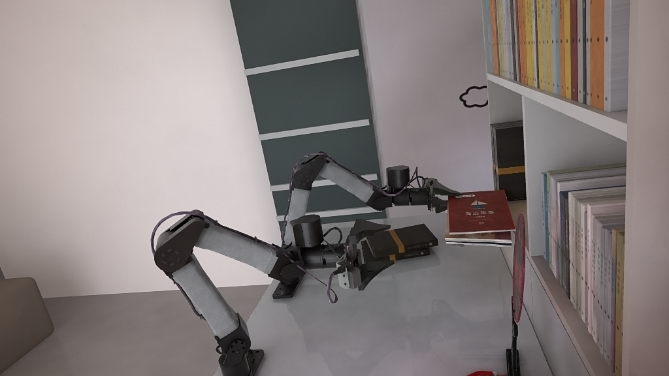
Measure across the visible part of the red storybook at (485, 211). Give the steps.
Real span: about 16.2 cm
Edges: (448, 214), (509, 210)
Span in pixels = sqrt((509 - 448)^2 + (214 - 210)^2) = 61 px
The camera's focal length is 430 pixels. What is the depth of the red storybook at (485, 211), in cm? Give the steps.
Depth = focal length * real span / span in pixels = 430 * 16.2 / 61 = 114.2 cm
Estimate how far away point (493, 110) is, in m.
1.364
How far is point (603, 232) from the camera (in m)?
0.603
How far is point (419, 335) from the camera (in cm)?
108.0
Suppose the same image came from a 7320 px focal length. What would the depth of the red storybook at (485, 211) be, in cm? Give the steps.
Depth = focal length * real span / span in pixels = 7320 * 16.2 / 61 = 1944.0 cm
